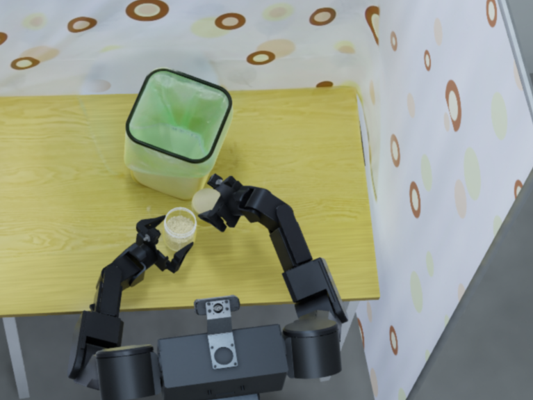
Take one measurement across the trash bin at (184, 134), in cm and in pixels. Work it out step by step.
Physical span ≈ 23.7 cm
Edge pixels: (129, 115), (219, 151)
Span in the image = √((219 − 129)² + (151 − 115)²) = 97 px
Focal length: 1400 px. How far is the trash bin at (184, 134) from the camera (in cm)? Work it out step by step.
Distance from the camera = focal length × physical span / span in the image = 1400 × 23.7 / 97 = 342.1 cm
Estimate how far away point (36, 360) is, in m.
4.203
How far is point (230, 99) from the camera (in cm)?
349.6
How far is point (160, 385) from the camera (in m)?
2.921
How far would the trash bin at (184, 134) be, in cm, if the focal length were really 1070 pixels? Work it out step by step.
Distance from the camera = focal length × physical span / span in the image = 1070 × 23.7 / 97 = 261.4 cm
